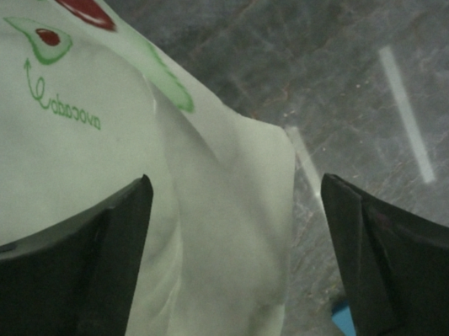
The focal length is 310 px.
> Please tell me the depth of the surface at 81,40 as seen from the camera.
About 219 millimetres.
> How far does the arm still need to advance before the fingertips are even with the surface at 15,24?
About 116 millimetres.
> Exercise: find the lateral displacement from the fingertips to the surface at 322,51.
Right: 68 millimetres.
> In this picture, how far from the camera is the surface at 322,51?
About 234 millimetres.
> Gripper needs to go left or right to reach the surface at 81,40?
Left.
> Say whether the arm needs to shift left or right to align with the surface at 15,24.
Left.
